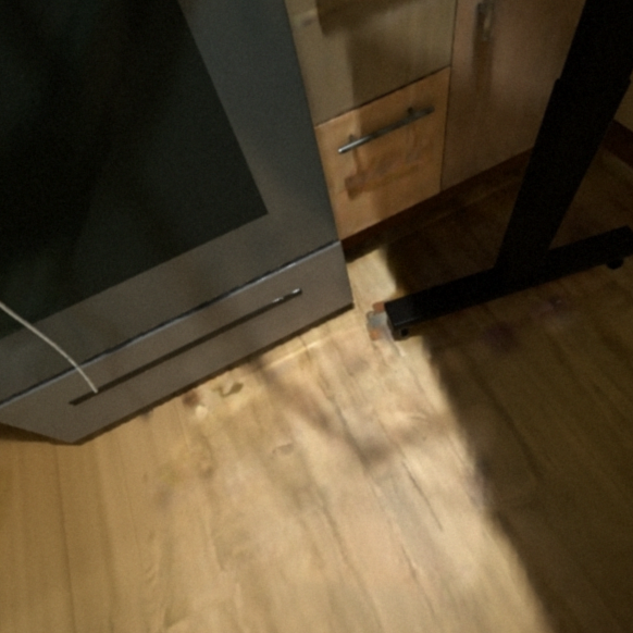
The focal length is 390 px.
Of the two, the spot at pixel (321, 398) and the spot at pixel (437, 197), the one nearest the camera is the spot at pixel (321, 398).
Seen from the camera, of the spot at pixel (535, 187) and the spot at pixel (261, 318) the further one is the spot at pixel (261, 318).
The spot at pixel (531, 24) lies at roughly seven hundred thirty-seven millimetres from the camera.
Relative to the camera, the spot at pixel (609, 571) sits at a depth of six hundred seventeen millimetres.
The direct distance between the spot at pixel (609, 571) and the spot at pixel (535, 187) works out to six hundred seventy-nine millimetres.
